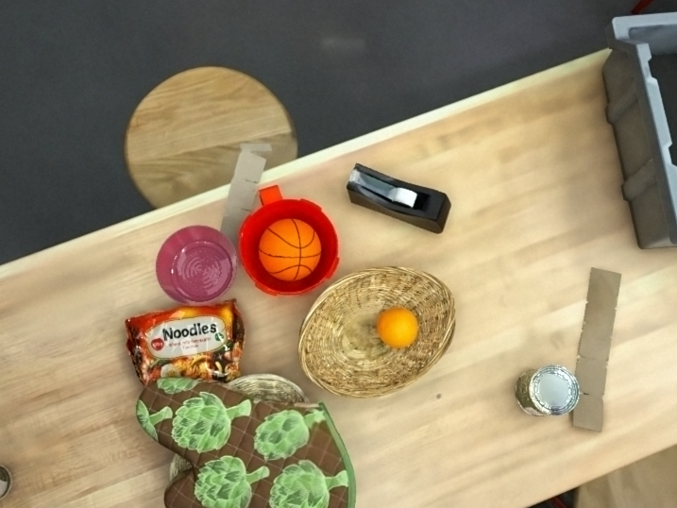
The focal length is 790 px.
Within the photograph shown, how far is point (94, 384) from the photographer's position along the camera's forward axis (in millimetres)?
1129

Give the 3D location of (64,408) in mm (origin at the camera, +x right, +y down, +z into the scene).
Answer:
(-391, 221, 1120)

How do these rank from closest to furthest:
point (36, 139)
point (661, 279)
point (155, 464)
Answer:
point (155, 464) → point (661, 279) → point (36, 139)

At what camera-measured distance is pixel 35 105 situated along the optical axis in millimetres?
2263

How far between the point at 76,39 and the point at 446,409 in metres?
1.73

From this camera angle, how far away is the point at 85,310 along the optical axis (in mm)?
1151

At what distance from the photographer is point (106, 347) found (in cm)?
114.1

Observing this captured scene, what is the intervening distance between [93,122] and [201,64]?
0.36 m

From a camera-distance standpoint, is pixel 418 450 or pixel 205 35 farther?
pixel 205 35

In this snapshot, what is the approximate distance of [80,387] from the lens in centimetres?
112.7

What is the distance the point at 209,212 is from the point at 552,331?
542 millimetres

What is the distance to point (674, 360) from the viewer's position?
46.37 inches

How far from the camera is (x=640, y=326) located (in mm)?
1186

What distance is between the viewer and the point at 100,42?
2317mm

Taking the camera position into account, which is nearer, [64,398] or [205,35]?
[64,398]

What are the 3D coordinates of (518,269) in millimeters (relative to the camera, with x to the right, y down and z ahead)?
(270, 23, 1196)

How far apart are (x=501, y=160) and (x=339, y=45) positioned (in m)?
1.25
